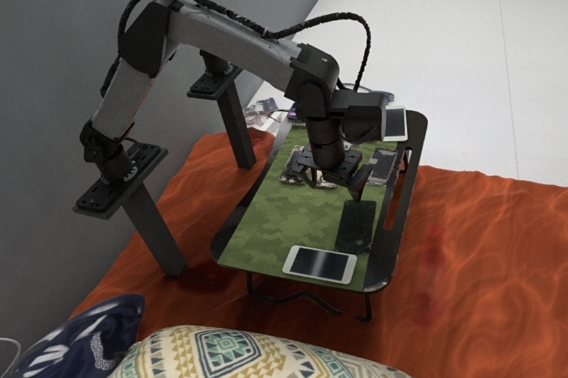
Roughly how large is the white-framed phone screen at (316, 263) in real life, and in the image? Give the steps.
True size ≈ 13.9 cm
Endpoints: (286, 258), (353, 270)
Size in the image = sqrt((353 - 286)^2 + (270 - 258)^2) = 68 px
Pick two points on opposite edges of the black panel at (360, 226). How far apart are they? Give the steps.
True size ≈ 7.4 cm
Endpoints: (339, 223), (373, 229)
Size in the image = sqrt((373 - 339)^2 + (229 - 223)^2) = 35 px
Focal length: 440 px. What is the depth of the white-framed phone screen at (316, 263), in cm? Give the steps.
Distance from the camera = focal length * true size / size in the image = 440 * 13.9 / 68 = 89.9 cm
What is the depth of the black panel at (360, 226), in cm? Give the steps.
Distance from the camera = focal length * true size / size in the image = 440 * 7.4 / 35 = 93.0 cm
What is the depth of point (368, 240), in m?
0.91
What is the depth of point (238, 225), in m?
0.98
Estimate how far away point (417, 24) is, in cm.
227.4
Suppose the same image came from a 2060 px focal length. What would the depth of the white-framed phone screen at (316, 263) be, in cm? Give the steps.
Distance from the camera = focal length * true size / size in the image = 2060 * 13.9 / 68 = 421.1 cm
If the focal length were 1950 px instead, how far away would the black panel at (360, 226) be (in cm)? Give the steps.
Distance from the camera = focal length * true size / size in the image = 1950 * 7.4 / 35 = 412.3 cm
